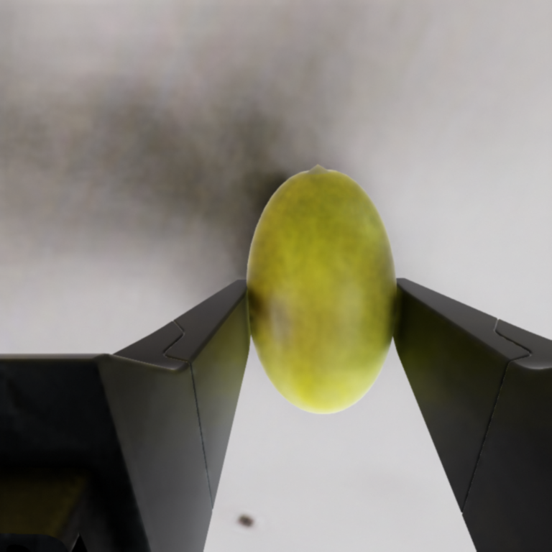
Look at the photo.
### Camera-to-big yellowish fruit at 302,322 range?
Roughly 0.086 meters from the viewpoint.

### Is the gap between the camera and point 11,223 smaller than 0.09 meters? Write 1 for yes and 0 for no.
0

### Point 444,283 from the big yellowish fruit at 302,322, distance?
About 0.075 meters, straight-line.

### Checking: how far is point 496,215 from my camera right now?
Close to 0.124 meters.

### Depth estimate for point 263,49, please.
About 0.105 meters.

